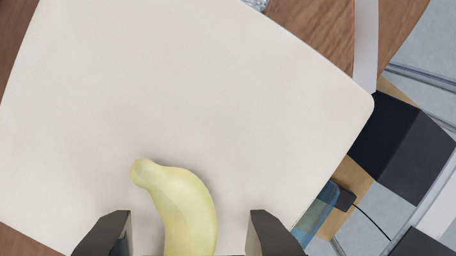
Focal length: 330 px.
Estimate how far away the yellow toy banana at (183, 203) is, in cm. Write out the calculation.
Actual size ≈ 2.2 cm
Edge pixels: (159, 214), (209, 192)
Size in the image = sqrt((209 - 159)^2 + (214 - 192)^2) = 55 px
Distance from the camera = focal length * actual size / size in the image = 330 * 2.2 / 55 = 13.2 cm
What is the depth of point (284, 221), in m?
0.155
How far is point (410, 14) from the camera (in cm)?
20.7
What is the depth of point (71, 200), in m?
0.151
